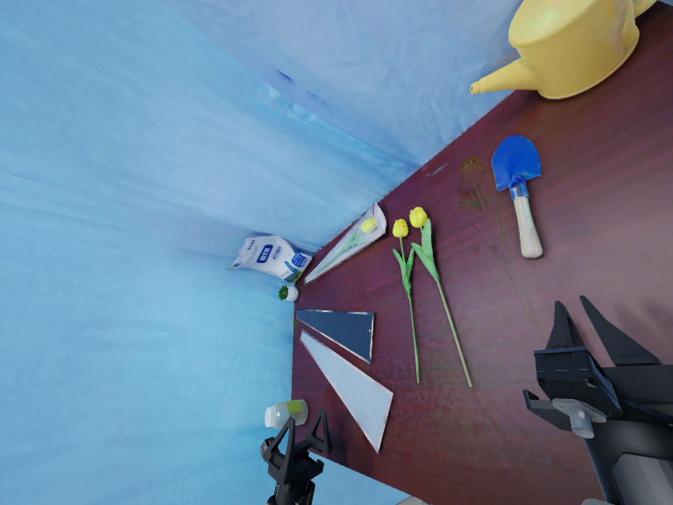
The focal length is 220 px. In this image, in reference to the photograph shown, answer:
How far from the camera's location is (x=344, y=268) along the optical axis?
2.227ft

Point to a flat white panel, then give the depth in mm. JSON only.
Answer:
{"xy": [356, 391], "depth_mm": 518}

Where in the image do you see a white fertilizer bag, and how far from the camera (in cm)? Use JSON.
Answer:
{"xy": [268, 249], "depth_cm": 83.4}

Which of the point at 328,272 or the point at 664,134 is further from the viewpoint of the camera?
the point at 328,272

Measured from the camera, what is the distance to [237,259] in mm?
788

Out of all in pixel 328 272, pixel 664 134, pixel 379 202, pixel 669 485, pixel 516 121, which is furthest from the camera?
pixel 328 272

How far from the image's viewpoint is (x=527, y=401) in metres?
0.18

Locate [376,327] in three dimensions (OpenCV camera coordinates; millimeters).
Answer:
(94, 177, 518)

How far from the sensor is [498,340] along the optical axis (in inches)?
12.65

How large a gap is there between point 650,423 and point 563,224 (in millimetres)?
239

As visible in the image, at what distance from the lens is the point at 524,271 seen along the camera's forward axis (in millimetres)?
315

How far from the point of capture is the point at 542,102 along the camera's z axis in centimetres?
34.6

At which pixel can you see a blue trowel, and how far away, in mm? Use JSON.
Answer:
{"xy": [512, 160], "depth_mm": 360}

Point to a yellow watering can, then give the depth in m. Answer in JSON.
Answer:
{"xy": [603, 38], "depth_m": 0.255}

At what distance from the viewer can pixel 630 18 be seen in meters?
0.25

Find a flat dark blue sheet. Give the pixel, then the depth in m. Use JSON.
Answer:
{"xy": [327, 323], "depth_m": 0.682}

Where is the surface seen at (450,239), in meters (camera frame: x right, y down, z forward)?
(0.217, -0.024, 0.417)

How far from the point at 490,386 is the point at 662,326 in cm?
18.5

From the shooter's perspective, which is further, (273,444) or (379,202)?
(379,202)

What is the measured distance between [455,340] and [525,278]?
0.14 meters

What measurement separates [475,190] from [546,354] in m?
0.34

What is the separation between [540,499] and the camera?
0.833 feet
